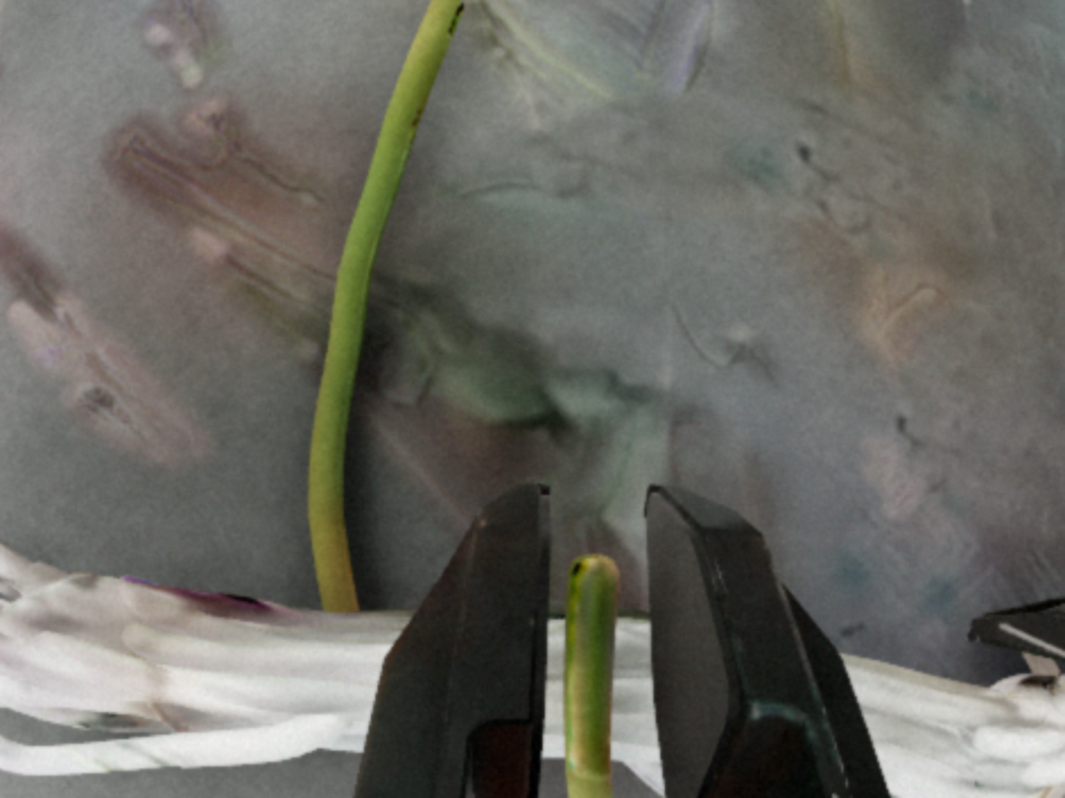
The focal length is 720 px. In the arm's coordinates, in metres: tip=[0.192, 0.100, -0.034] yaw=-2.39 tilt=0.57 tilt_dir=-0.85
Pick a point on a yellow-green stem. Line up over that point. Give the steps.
Yellow-green stem: at (394, 161)
Going straight down, the gripper lands at: (588, 493)
Error right in the picture ≈ -0.040 m
Error up in the picture ≈ 0.060 m
Picture right, in the arm's axes = (cos(yaw), sin(yaw)) = (cos(-2.39), sin(-2.39)) = (-0.731, -0.683)
Picture up, in the arm's axes = (-sin(yaw), cos(yaw)) = (0.683, -0.731)
Move = error right × picture right + error up × picture up = -0.040 × (-0.731, -0.683) + 0.060 × (0.683, -0.731) = (0.070, -0.017) m
Goal = tip + move = (0.192, 0.100) + (0.070, -0.017) = (0.262, 0.083) m
Distance to move = √(0.070² + (-0.017)²) = 0.072 m
Lined up already (within 0.02 m)? 0.072 ≥ 0.02, so no
